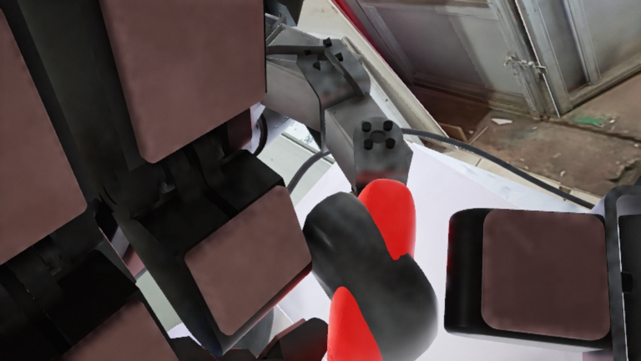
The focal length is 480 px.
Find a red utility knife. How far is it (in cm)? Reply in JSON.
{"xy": [398, 203], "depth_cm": 10.7}
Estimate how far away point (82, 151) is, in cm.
7.9
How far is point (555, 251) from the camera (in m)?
0.086
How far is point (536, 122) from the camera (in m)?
1.593
